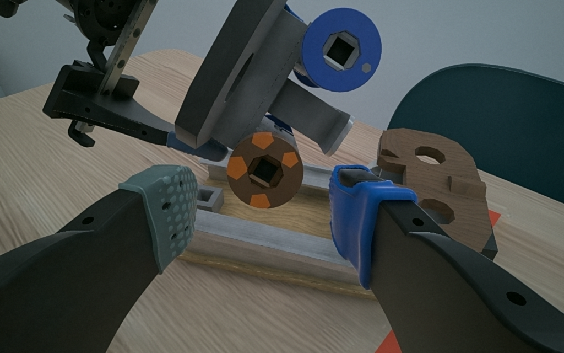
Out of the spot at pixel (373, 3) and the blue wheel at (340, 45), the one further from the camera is the spot at pixel (373, 3).
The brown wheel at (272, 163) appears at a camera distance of 16.1 centimeters.
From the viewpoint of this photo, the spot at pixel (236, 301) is 29.7 centimeters away.
